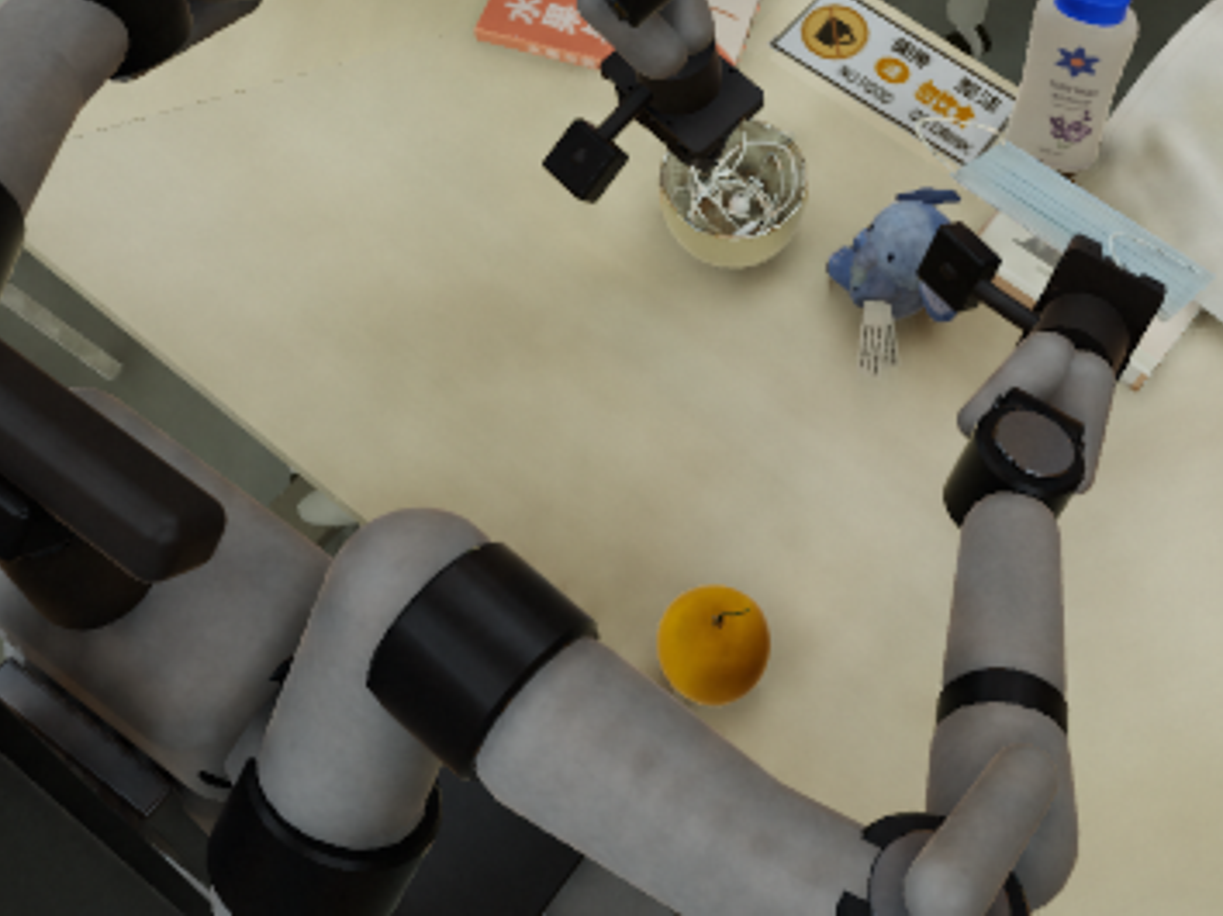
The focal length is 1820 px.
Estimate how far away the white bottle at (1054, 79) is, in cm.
136.5
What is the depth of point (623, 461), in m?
1.297
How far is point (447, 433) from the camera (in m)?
1.300
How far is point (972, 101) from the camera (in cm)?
148.5
